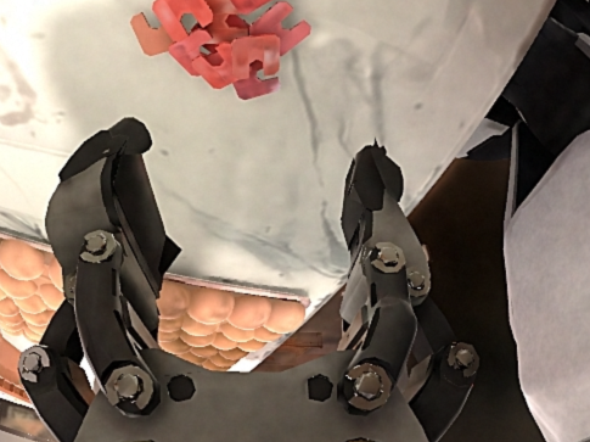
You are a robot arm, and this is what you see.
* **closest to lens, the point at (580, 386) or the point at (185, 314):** point at (580, 386)
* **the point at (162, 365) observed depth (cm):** 6.3
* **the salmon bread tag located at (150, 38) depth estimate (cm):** 14.4
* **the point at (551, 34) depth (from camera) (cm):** 42.1
